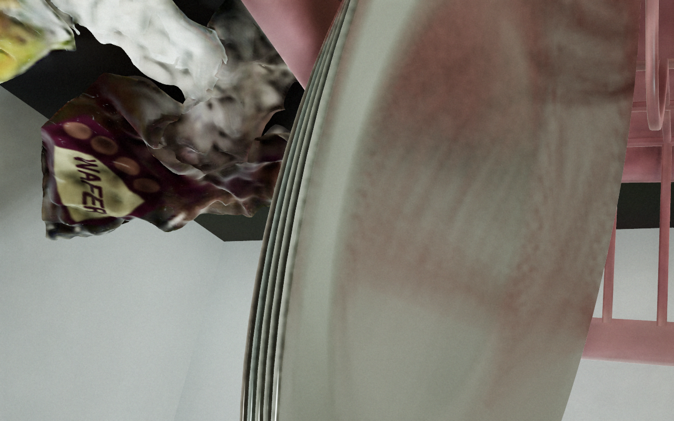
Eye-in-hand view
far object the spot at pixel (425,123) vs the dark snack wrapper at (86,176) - the dark snack wrapper at (86,176)
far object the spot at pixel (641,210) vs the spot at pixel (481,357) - the spot at pixel (641,210)
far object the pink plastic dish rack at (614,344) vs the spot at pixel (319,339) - the pink plastic dish rack at (614,344)
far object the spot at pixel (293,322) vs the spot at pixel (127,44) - the spot at pixel (127,44)
